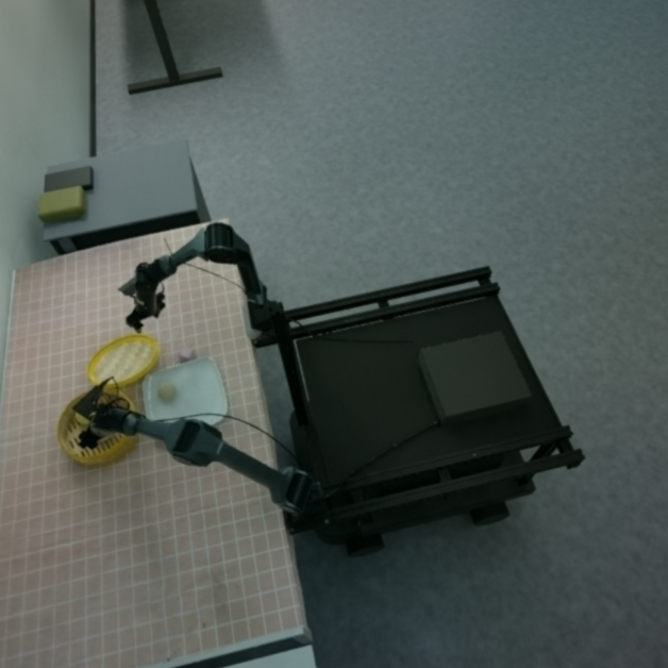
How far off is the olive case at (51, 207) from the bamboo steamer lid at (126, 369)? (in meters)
approximately 0.83 m
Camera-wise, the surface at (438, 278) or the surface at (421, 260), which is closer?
the surface at (438, 278)
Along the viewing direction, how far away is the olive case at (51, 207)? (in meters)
approximately 2.08 m
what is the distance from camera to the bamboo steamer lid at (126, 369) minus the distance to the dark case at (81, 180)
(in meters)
approximately -0.49 m
